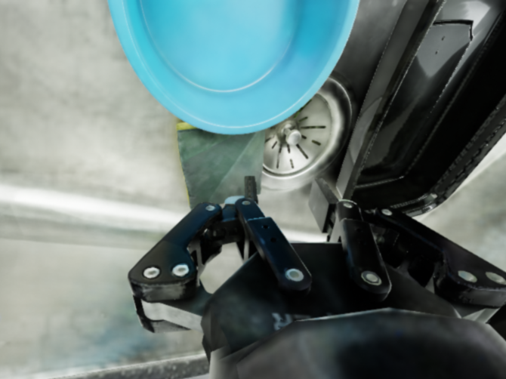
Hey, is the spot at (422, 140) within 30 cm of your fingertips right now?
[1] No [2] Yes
2
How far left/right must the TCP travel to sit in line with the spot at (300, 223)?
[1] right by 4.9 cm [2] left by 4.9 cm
1
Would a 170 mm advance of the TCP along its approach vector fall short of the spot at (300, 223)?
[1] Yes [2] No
2
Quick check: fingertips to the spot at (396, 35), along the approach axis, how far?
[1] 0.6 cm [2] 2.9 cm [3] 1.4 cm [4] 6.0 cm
4
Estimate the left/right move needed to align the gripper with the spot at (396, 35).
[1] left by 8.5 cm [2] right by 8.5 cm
2
